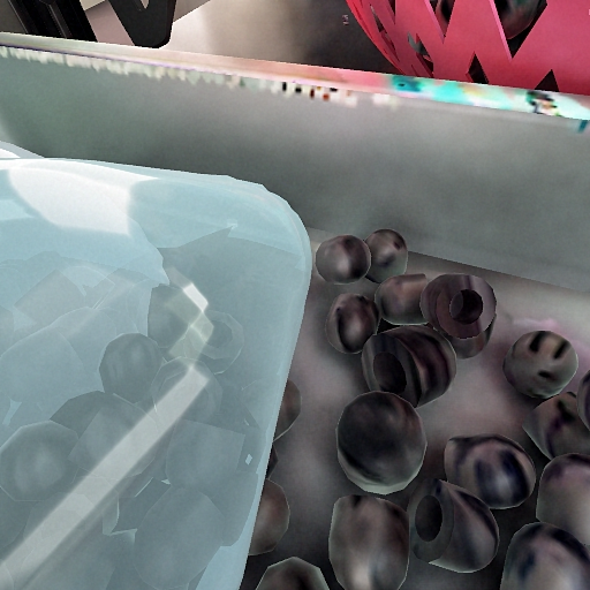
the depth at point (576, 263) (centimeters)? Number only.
10.3
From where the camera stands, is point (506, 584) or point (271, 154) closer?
point (506, 584)
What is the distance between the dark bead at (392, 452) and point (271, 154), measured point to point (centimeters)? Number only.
9.2
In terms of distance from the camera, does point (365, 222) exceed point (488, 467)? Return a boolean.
True
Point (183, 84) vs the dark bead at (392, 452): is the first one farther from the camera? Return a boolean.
True
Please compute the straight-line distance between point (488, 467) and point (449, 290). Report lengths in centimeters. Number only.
3.3
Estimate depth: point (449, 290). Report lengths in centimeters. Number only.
8.1
